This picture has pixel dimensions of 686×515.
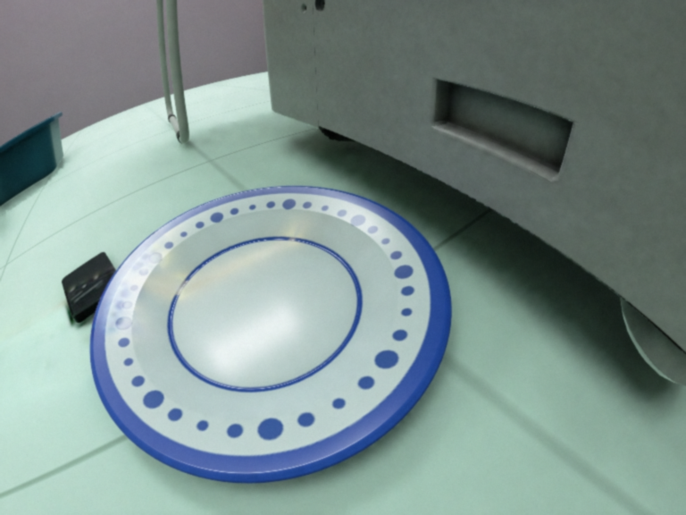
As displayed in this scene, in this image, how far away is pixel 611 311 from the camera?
0.152 meters

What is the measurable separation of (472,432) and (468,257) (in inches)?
4.86

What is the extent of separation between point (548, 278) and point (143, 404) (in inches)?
9.99

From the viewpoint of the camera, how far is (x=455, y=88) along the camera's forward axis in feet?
0.462

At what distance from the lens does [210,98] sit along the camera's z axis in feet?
2.591

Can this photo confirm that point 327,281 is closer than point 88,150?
Yes

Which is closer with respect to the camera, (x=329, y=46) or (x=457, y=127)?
(x=457, y=127)

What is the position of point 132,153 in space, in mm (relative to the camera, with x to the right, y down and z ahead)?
(-385, -190, 434)

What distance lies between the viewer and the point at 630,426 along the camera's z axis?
0.299 feet

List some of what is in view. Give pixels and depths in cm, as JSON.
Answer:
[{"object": "blue white dish", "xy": [323, 321], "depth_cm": 15.9}, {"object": "blue container", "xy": [37, 153], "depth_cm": 38.7}]

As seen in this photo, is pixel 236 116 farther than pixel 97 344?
Yes

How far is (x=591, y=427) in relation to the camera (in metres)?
0.098

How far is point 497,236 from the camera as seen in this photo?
219 millimetres

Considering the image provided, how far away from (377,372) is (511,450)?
2.93 inches

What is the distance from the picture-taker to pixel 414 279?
0.159 m

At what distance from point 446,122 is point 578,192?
0.087m

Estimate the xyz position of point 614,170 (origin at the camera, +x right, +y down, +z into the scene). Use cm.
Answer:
(10.5, -3.4, 7.9)

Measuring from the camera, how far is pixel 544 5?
6.9cm
